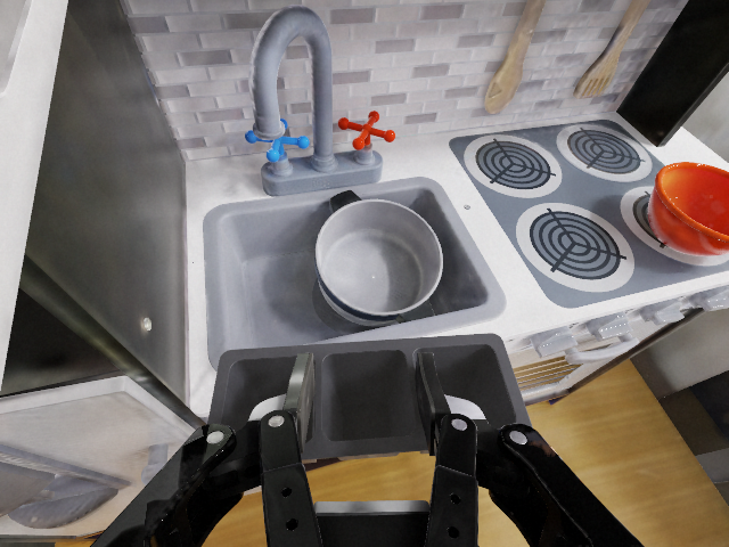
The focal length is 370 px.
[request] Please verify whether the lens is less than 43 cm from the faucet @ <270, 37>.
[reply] yes
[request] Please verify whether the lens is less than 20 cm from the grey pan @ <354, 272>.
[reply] no
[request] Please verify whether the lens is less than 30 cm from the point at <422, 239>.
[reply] no
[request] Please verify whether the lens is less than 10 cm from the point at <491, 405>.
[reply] no
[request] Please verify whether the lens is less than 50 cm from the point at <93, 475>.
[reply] yes
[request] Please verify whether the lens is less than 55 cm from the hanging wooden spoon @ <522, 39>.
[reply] yes
